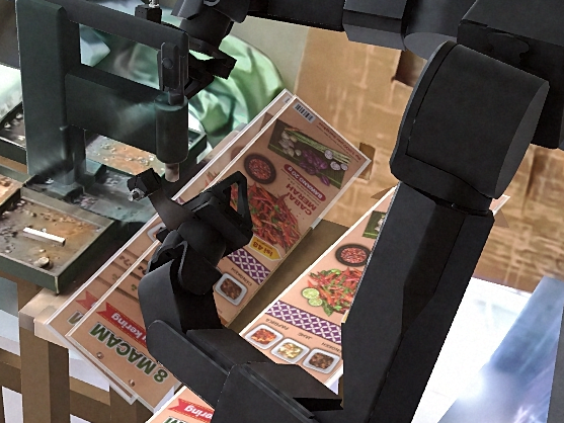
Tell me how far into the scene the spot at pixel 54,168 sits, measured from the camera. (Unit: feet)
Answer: Around 8.0 ft
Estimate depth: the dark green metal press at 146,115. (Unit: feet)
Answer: Around 7.6 ft
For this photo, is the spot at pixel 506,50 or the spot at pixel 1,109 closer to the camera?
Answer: The spot at pixel 506,50
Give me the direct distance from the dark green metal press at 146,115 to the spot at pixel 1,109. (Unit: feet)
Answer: Around 1.1 ft
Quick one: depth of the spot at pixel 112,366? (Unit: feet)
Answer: Around 7.2 ft
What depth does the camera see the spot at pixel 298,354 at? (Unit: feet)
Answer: Around 7.4 ft
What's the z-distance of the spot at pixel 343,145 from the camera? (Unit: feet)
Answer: Around 8.5 ft
